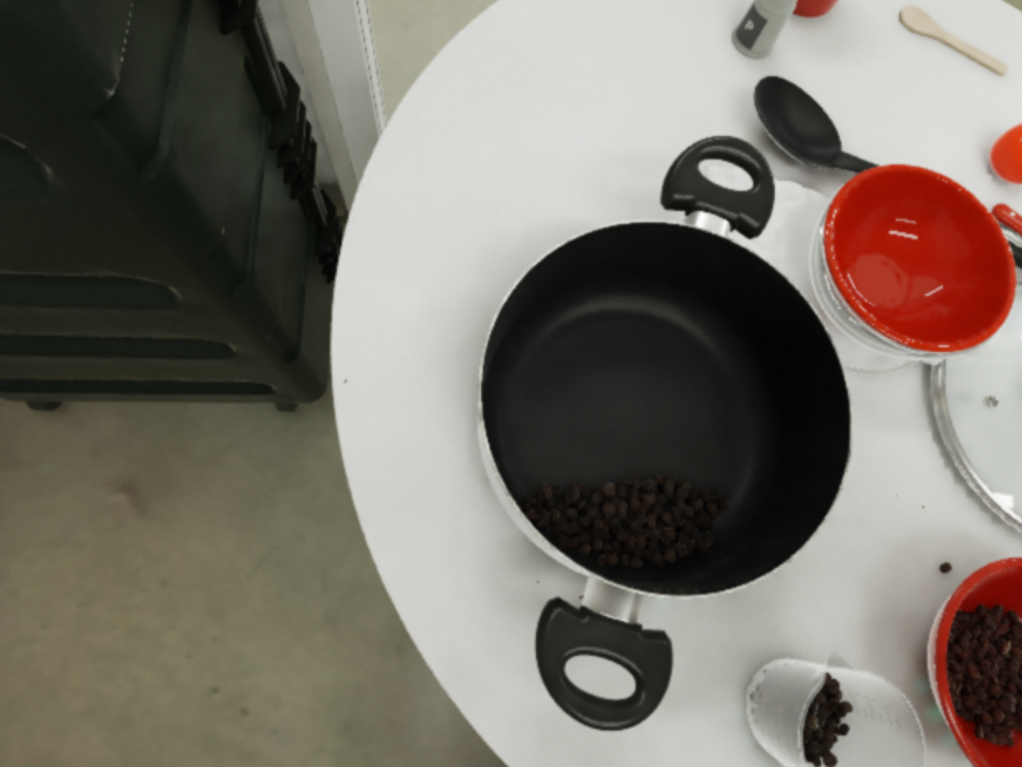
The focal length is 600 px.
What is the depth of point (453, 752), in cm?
102.4
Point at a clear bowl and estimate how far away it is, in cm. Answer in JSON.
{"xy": [880, 346], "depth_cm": 46.9}
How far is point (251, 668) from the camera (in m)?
1.015
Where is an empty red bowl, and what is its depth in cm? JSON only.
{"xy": [924, 248], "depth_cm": 53.0}
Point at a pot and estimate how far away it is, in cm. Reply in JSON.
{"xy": [669, 381], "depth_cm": 49.0}
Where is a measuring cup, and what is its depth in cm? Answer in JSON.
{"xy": [876, 721], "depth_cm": 39.6}
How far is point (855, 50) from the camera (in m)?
0.616
